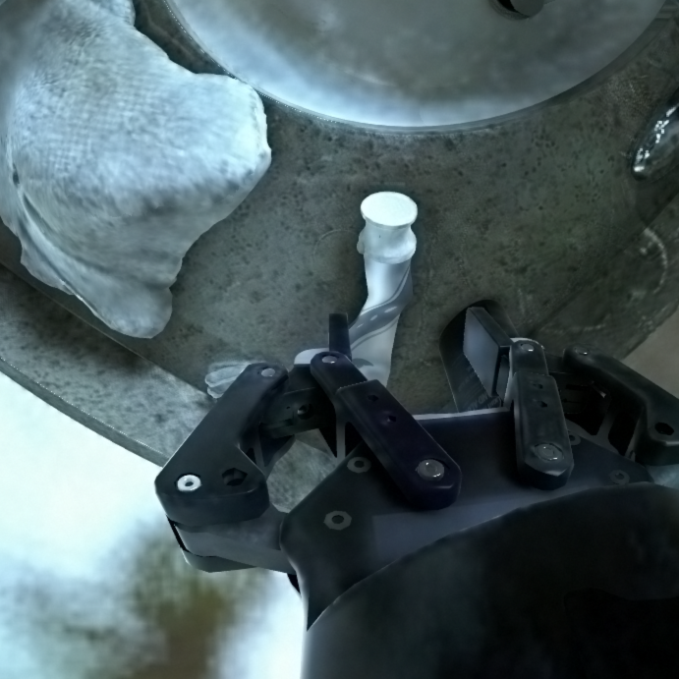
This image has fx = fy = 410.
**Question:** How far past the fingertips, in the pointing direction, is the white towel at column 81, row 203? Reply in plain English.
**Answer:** Depth-wise, along the approach, the white towel at column 81, row 203 lies in front of the fingers by 0.024m.

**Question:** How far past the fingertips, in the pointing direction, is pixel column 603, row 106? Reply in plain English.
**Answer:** Depth-wise, along the approach, pixel column 603, row 106 lies in front of the fingers by 0.077m.

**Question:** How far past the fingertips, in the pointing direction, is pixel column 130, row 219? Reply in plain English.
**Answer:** Depth-wise, along the approach, pixel column 130, row 219 lies in front of the fingers by 0.032m.

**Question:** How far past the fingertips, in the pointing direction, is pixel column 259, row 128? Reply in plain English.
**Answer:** Depth-wise, along the approach, pixel column 259, row 128 lies in front of the fingers by 0.054m.

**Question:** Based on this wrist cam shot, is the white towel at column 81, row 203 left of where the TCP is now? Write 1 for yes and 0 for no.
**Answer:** 1

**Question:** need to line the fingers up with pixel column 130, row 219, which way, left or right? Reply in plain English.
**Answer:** The lateral correction needed for pixel column 130, row 219 is to the left.

